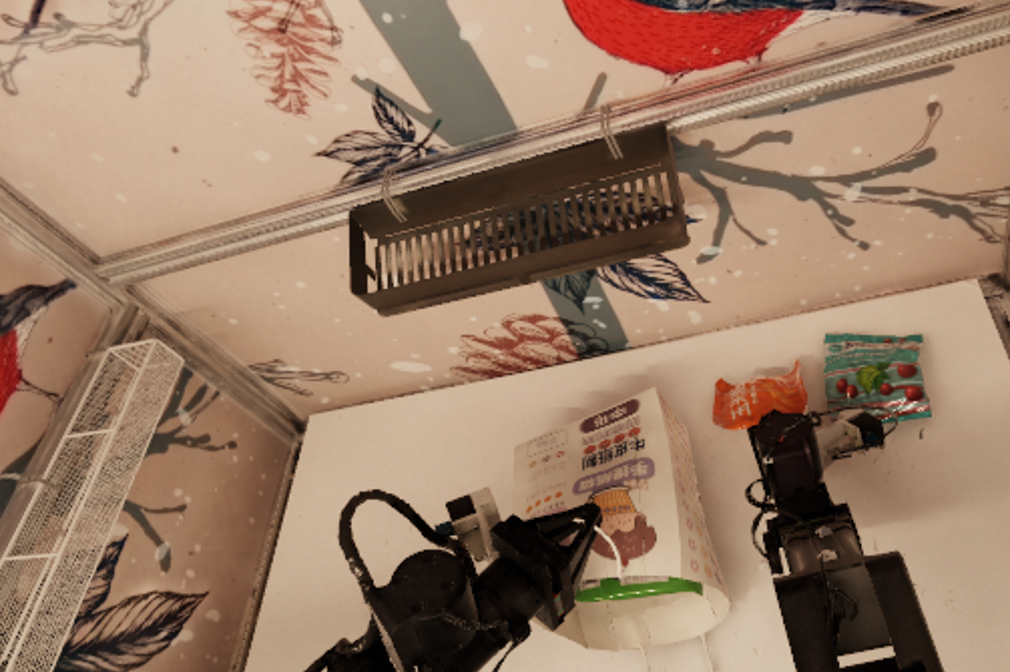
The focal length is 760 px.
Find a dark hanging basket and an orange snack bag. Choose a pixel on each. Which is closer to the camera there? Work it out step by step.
Dark hanging basket: pixel (629, 245), depth ≈ 82.2 cm
Orange snack bag: pixel (768, 398), depth ≈ 99.0 cm
Depths: 82.2 < 99.0
Closer: dark hanging basket
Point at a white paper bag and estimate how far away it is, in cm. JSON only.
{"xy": [657, 434], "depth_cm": 90.8}
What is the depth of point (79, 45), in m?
0.799
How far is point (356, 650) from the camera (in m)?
0.604
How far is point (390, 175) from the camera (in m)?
0.899
